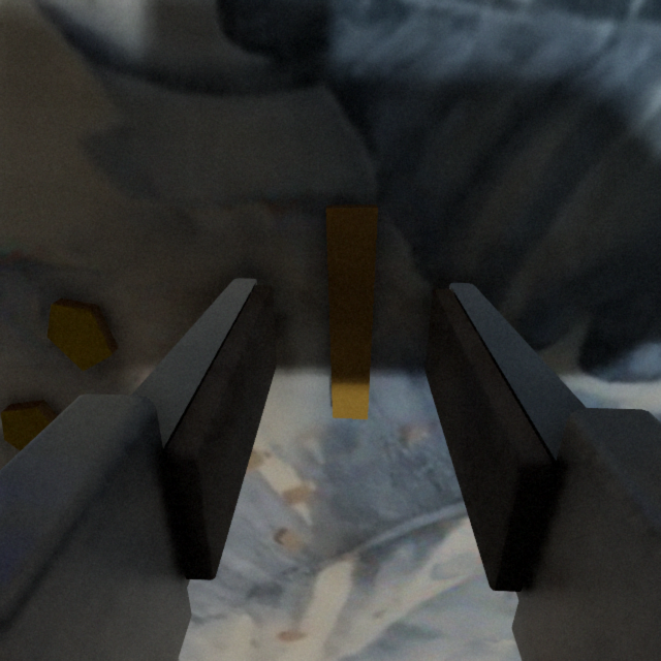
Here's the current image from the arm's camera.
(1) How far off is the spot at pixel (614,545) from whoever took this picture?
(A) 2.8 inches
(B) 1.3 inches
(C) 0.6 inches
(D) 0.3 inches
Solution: B
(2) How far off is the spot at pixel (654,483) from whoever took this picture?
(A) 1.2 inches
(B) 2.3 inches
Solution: A
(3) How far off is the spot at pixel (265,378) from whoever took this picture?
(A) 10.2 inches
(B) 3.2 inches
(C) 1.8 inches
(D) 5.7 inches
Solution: B
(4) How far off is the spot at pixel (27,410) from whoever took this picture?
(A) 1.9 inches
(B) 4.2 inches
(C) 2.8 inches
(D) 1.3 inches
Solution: B
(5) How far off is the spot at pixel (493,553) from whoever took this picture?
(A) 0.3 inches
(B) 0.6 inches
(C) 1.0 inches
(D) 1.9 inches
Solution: D
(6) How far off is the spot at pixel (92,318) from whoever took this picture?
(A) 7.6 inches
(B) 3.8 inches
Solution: B
